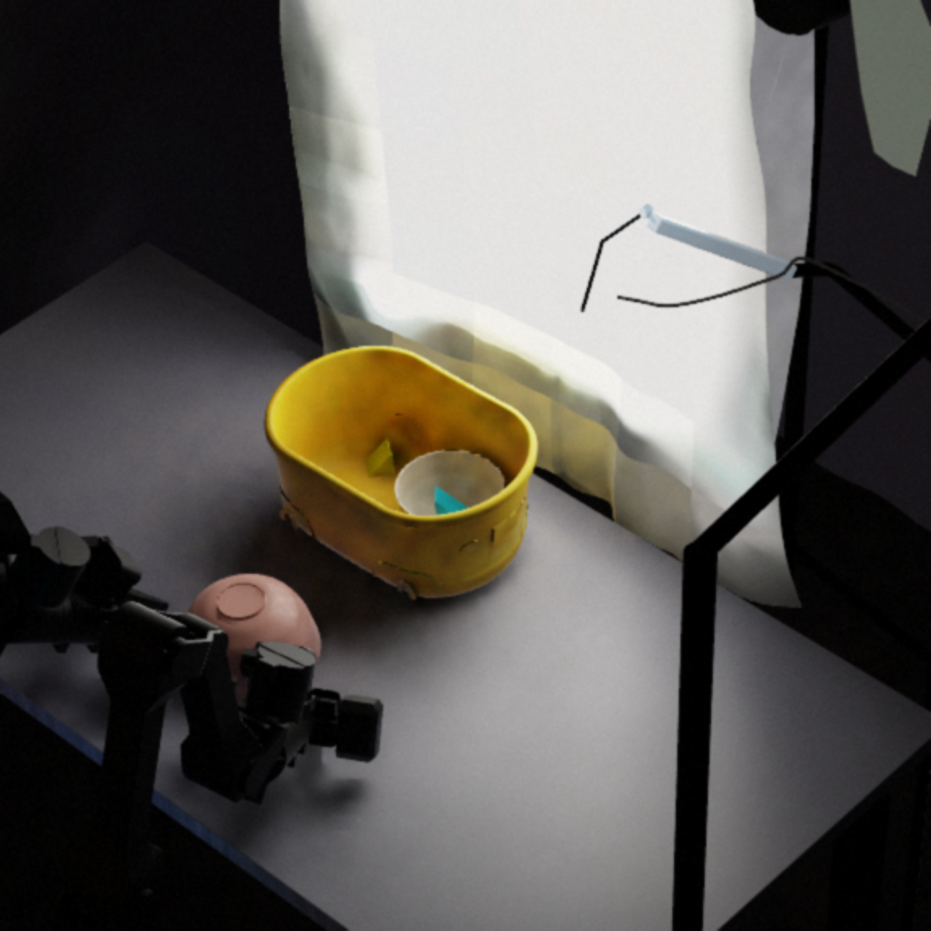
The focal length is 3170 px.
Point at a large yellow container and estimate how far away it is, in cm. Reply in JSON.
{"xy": [366, 400], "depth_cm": 349.4}
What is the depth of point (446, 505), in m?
3.403
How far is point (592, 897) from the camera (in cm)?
304.5
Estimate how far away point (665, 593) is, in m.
3.345
